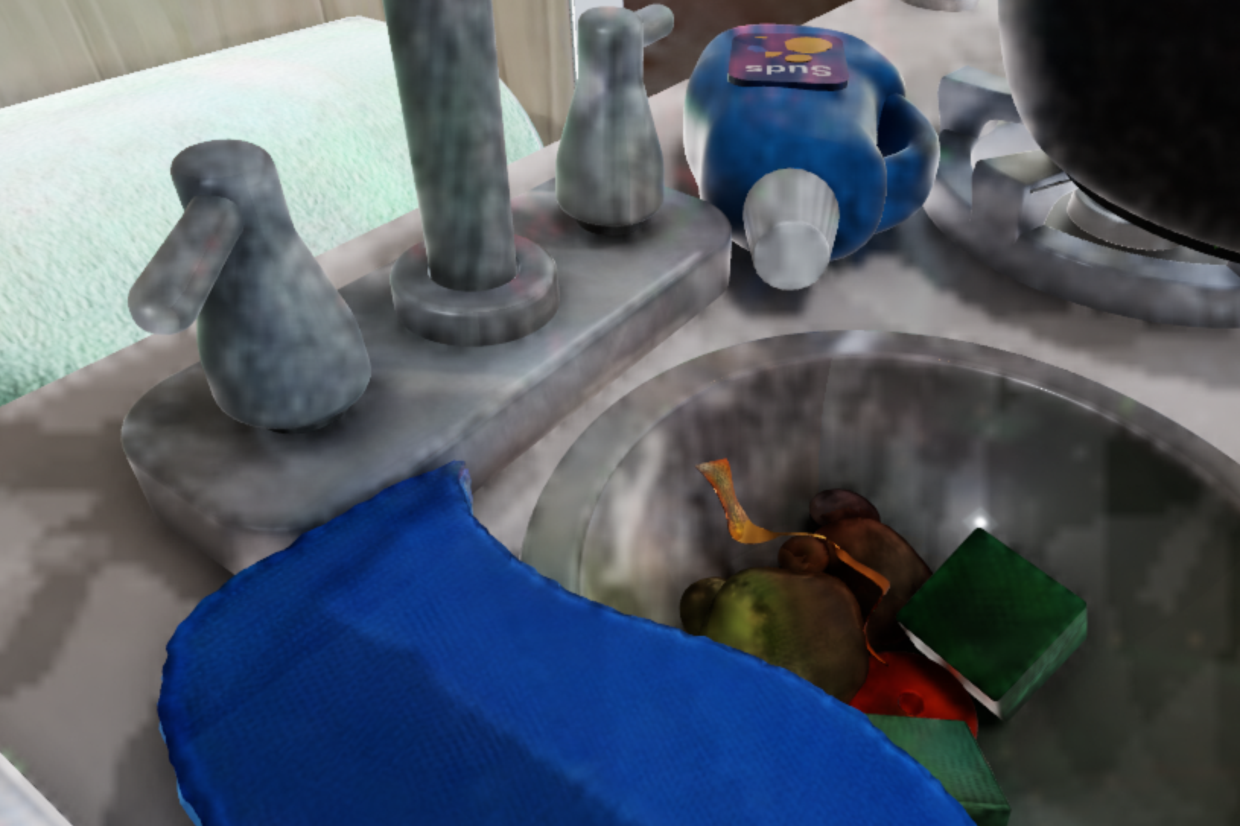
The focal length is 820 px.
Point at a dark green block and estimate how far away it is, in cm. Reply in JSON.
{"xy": [1000, 627], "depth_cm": 18.6}
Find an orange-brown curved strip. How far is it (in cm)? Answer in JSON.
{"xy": [732, 511], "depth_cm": 19.5}
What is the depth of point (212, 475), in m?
0.15
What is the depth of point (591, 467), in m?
0.17
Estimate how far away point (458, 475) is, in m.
0.15
